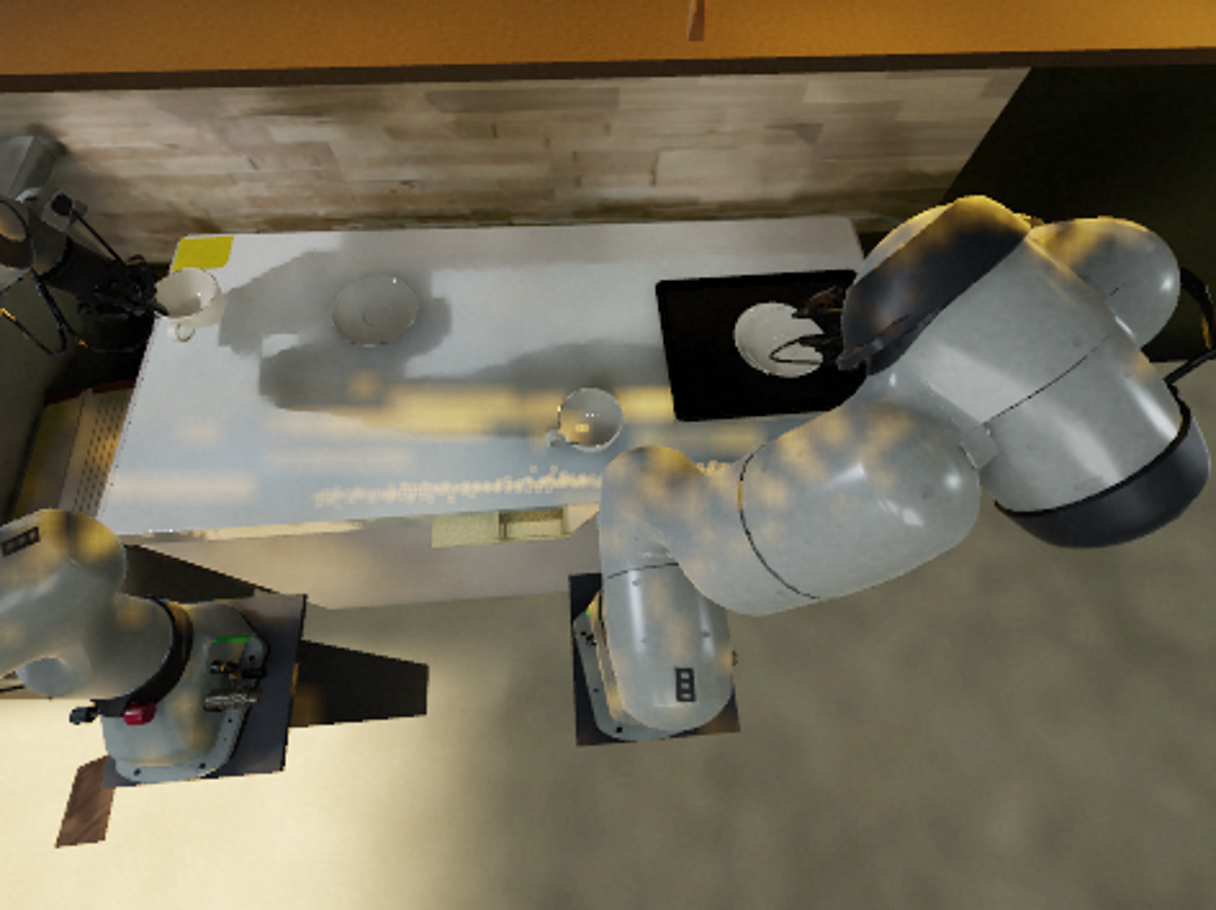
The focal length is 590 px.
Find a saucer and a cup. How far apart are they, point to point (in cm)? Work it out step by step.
Saucer: at (374, 296), depth ≈ 110.1 cm
Cup: at (597, 420), depth ≈ 100.5 cm
Gap across the image ≈ 48.2 cm
Depth gap = 110.1 − 100.5 = 9.6 cm
Distance = √(gap across the image² + depth gap²) = √(48.2² + 9.6²) = 49.1 cm
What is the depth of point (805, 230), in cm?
121.1
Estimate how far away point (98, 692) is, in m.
0.632
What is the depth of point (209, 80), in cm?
55.9
